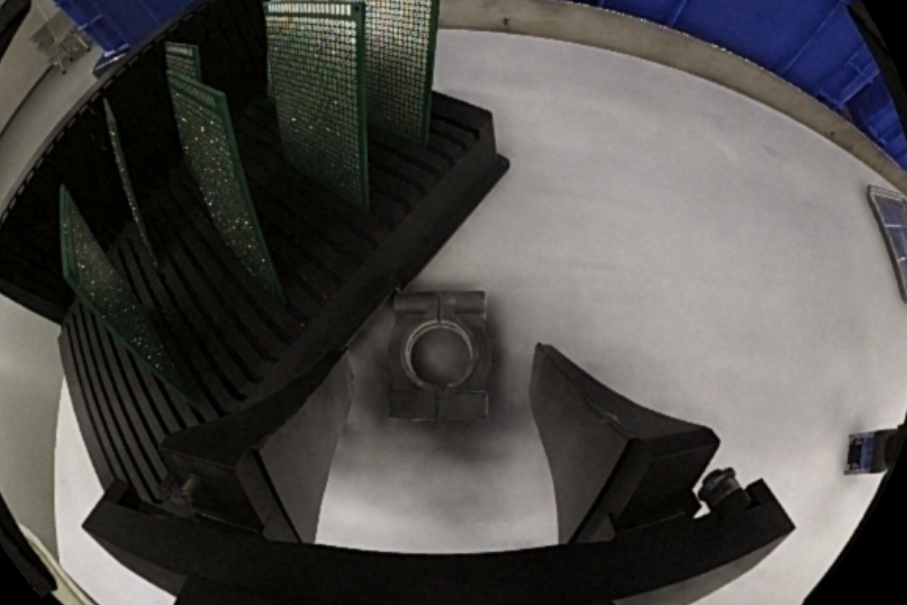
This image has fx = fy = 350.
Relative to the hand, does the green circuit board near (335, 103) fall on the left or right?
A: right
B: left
B

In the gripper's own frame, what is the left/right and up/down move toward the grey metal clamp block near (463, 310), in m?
right 0.009 m, up 0.014 m

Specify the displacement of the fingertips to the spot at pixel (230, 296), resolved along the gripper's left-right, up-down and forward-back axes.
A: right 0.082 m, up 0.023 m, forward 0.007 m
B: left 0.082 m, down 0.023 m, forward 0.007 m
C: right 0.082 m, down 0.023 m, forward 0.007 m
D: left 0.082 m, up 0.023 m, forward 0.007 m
D

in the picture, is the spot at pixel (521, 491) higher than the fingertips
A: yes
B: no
B

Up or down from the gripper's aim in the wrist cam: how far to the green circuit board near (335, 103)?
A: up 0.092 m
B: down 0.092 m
A

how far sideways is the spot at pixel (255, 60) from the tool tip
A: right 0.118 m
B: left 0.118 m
B

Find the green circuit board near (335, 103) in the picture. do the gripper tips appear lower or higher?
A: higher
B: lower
B

